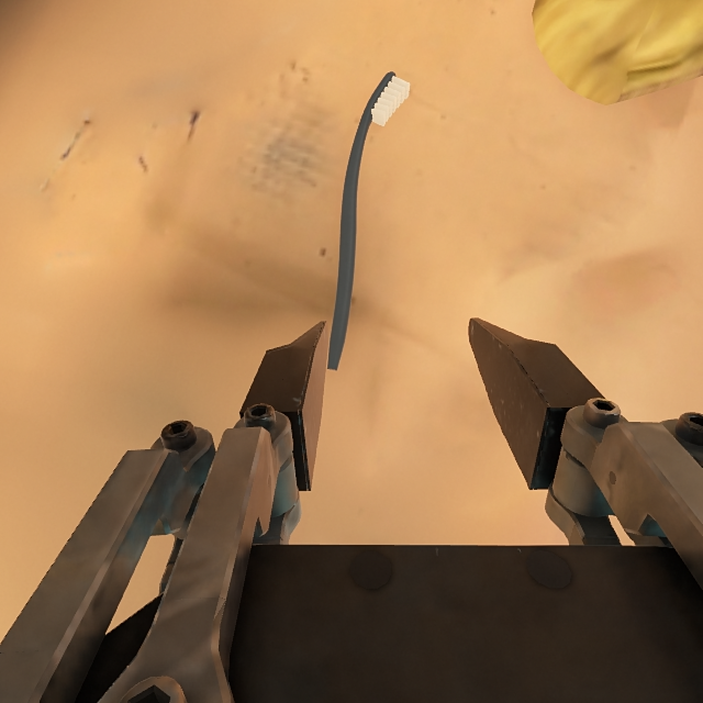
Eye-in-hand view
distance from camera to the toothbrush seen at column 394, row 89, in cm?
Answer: 24.5 centimeters
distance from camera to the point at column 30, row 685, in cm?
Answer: 3.3 centimeters
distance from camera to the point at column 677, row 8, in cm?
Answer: 22.7 centimeters
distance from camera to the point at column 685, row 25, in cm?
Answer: 22.9 centimeters
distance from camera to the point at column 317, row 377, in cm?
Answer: 10.6 centimeters
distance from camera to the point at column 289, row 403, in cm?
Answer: 8.2 centimeters
